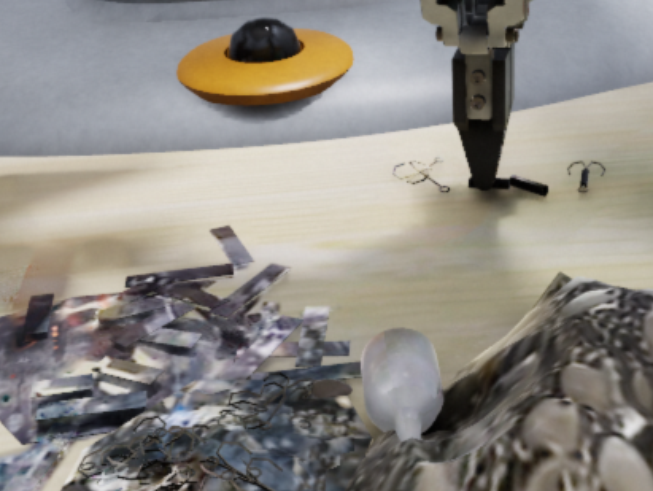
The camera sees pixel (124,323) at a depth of 16.5 inches.
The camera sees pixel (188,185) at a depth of 20.6 inches.
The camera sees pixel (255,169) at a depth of 21.0 inches.
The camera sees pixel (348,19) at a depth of 27.7 inches.
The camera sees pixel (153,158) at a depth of 21.8 inches.
